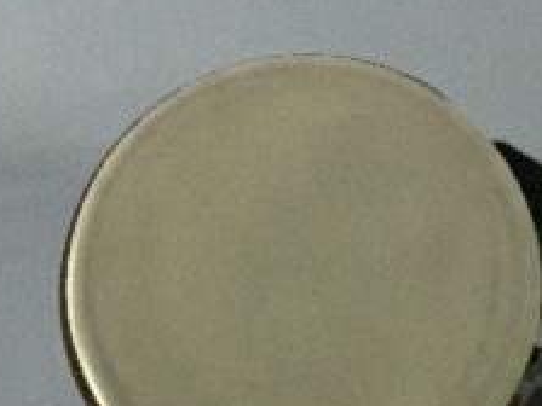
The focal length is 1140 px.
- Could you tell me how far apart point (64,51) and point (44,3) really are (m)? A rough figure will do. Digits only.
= 0.05
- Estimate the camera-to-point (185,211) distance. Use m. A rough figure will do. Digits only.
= 0.15
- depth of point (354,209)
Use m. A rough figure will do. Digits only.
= 0.15
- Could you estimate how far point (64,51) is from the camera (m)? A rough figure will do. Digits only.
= 0.87
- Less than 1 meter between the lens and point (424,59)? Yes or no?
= Yes.
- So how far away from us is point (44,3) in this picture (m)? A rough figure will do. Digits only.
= 0.83
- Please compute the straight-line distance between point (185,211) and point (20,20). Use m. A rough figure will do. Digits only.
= 0.73
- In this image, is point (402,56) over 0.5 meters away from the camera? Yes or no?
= Yes.
